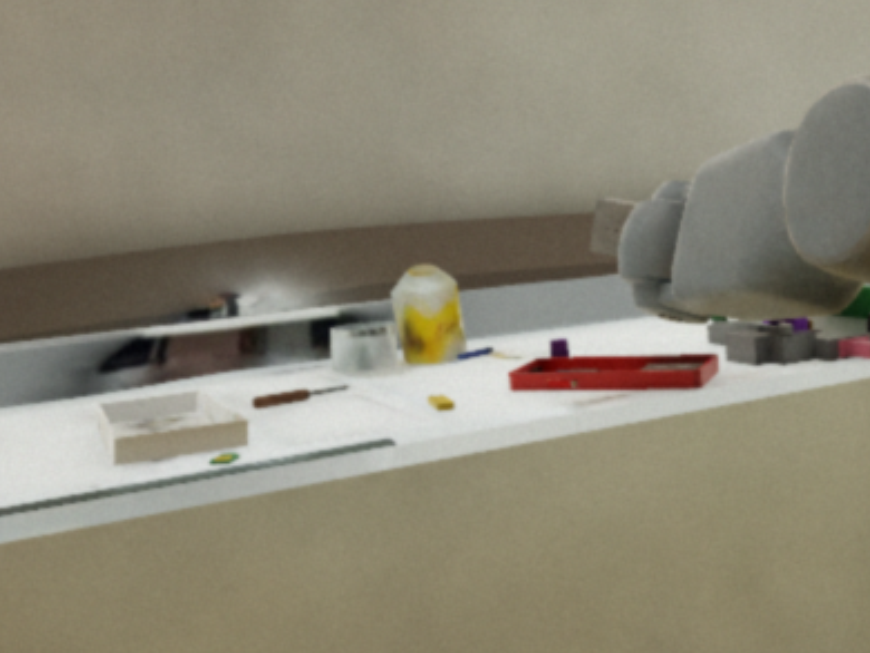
- Planning a pinch grasp: is the bottle at pixel (429, 337) narrower than the 0.042 metres finger gap?
= no
